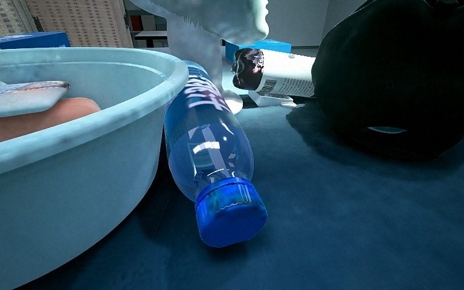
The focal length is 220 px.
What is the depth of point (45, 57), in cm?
23.4
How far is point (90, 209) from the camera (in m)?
0.112
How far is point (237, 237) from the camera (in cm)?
12.7
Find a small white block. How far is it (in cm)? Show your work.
Position in the image: (285, 101)
Endpoints: (251, 98), (294, 102)
Size in the image = √((294 - 251)² + (102 - 98)²) = 43 px
Actual size ≈ 7.2 cm
Distance = focal length · actual size / size in the image = 220 · 7.2 / 43 = 36.8 cm
